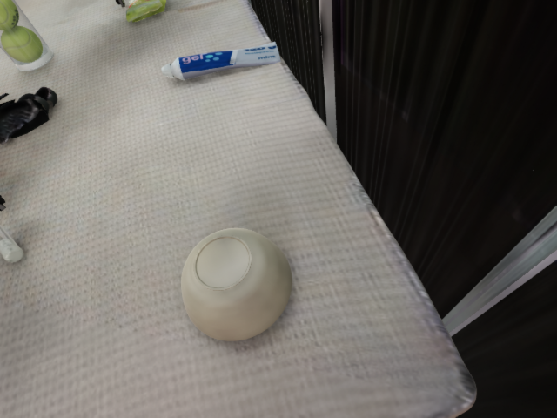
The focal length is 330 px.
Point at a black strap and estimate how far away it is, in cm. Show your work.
Location: (10, 124)
Edges: (19, 98), (33, 129)
Span in pixels = √((33 − 19)² + (129 − 98)²) = 34 px
True span ≈ 5.3 cm
Depth = focal length × true span ÷ span in pixels = 330 × 5.3 ÷ 34 = 51.4 cm
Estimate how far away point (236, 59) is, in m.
0.551
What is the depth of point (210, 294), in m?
0.296
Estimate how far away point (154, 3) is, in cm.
70.5
